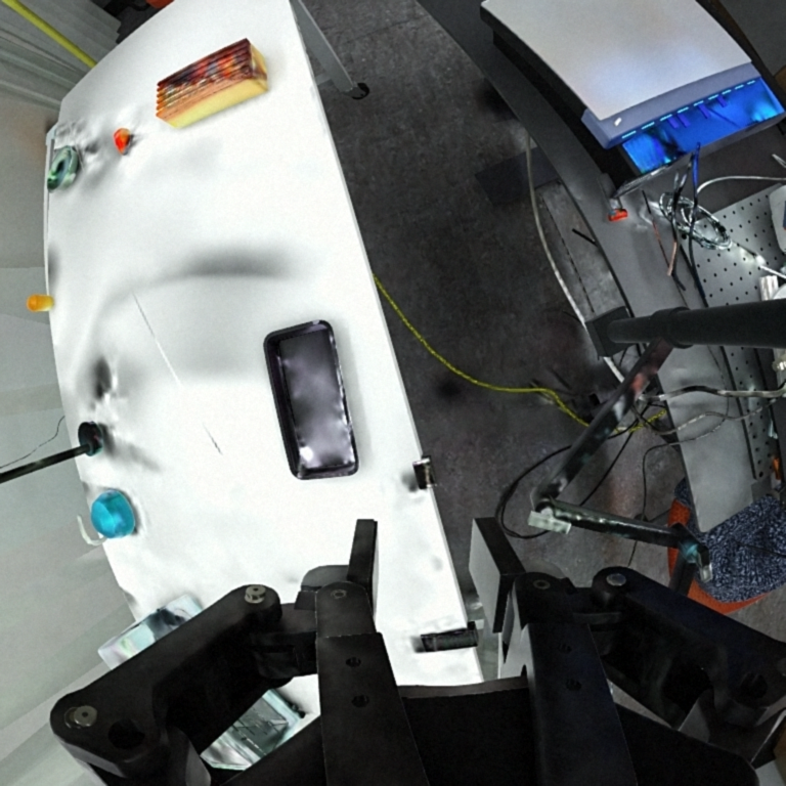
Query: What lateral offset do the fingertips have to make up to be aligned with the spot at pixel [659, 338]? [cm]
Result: 25.9 right
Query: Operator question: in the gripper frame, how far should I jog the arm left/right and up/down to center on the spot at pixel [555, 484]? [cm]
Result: 15.5 right / 7.2 down
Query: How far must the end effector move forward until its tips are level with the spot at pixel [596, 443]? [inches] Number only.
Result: 9.2
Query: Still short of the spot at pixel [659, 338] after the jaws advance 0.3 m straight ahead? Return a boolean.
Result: False
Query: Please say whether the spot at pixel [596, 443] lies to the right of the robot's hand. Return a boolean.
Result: True
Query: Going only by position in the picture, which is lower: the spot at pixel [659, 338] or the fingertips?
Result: The fingertips
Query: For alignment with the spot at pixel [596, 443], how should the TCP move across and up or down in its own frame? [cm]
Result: 19.3 right / 2.7 down
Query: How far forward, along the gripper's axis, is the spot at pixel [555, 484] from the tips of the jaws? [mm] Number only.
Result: 242
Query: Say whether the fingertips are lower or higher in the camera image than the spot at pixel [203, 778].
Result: Higher
